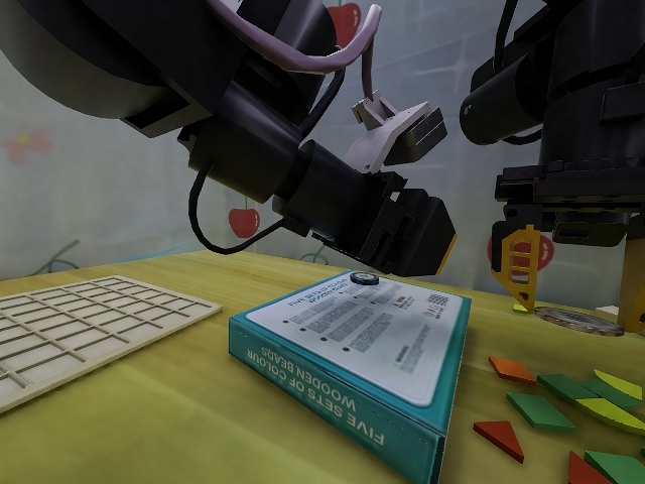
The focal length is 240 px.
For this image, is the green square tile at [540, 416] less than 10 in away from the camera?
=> yes
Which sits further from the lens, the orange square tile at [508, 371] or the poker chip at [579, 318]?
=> the orange square tile
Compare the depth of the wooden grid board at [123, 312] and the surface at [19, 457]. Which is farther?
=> the wooden grid board at [123, 312]
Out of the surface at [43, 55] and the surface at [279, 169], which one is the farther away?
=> the surface at [279, 169]
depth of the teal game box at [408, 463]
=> about 4.5 in
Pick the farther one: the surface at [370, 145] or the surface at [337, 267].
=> the surface at [337, 267]
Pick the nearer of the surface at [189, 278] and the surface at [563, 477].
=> the surface at [563, 477]
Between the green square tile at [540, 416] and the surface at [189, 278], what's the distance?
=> about 17.4 in
